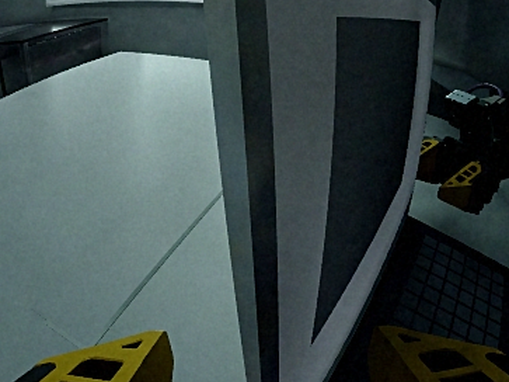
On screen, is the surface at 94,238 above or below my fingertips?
above
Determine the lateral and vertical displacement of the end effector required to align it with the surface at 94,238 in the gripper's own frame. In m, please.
left 0.170 m, then down 0.087 m
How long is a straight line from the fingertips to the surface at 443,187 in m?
0.312 m
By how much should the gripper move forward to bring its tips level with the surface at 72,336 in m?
0.095 m
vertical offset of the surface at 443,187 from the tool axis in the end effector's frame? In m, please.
down 0.038 m
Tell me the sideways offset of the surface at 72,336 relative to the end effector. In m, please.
left 0.150 m
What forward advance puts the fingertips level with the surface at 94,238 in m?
0.206 m
